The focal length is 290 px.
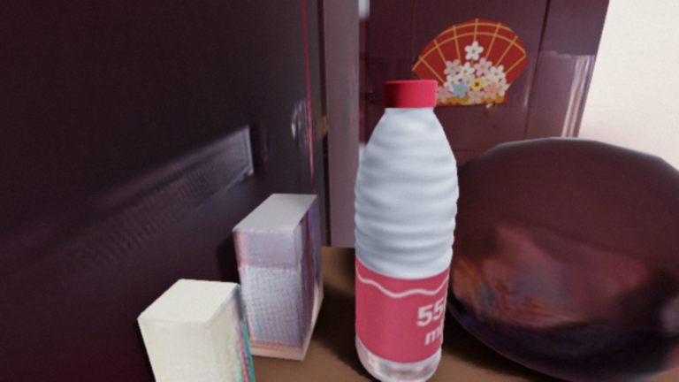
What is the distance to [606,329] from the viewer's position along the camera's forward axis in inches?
6.24

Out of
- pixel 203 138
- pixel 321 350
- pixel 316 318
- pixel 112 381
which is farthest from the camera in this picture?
pixel 316 318

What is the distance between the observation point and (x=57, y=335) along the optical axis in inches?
4.47

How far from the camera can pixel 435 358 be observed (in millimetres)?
200

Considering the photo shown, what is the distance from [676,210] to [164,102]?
0.288 metres

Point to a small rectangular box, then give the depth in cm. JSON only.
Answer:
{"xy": [293, 278], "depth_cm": 19.9}

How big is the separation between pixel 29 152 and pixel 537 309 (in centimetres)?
25.2

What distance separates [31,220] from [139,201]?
0.047 m

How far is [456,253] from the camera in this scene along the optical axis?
21.2 centimetres

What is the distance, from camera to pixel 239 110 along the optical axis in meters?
0.249

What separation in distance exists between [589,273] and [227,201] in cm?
24.2

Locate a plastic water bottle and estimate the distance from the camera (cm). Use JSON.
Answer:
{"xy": [397, 245], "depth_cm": 16.4}

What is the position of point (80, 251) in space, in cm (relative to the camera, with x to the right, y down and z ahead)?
(-10.8, 2.5, 12.1)

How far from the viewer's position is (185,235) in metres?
0.185

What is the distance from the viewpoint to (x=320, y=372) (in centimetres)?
21.4

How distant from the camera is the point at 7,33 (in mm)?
96

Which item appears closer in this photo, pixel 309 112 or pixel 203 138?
pixel 203 138

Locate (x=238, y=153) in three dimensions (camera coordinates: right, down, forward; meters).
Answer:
(-0.087, -0.032, 0.250)

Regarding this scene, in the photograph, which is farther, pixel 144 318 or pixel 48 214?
pixel 144 318
